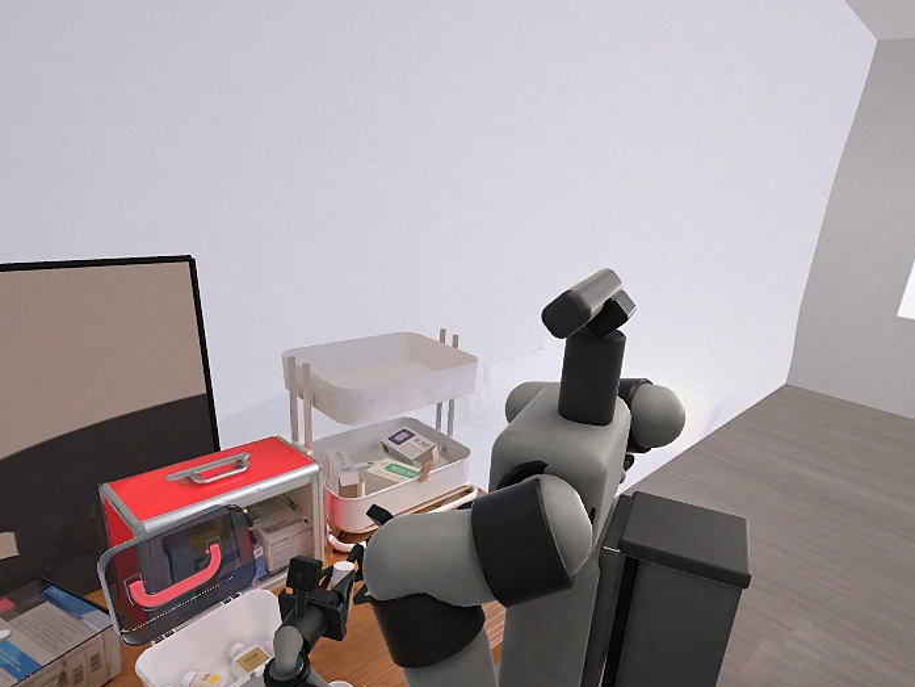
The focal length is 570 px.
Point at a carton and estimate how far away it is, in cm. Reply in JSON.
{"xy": [63, 627], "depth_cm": 90.9}
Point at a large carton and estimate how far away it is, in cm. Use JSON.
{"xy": [19, 657], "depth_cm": 84.0}
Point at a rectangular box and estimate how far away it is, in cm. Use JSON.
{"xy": [108, 650], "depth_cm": 91.4}
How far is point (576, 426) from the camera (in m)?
0.574
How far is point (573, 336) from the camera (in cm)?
56.5
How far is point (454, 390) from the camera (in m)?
1.392
